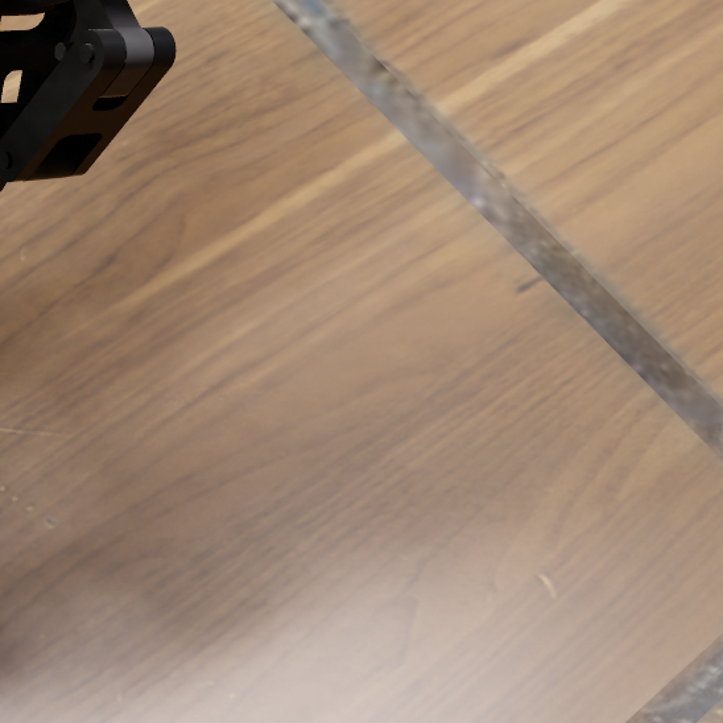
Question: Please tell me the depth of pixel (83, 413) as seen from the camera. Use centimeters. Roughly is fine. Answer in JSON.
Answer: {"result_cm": 91}

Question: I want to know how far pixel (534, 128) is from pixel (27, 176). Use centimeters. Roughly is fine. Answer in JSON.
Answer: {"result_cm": 38}

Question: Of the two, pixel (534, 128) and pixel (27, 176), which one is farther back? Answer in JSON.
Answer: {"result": "pixel (534, 128)"}

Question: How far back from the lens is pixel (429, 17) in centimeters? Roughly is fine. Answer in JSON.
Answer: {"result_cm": 104}

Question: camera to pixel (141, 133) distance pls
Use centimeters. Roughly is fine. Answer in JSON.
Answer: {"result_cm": 98}

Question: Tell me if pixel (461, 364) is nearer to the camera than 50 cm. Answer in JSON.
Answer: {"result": false}

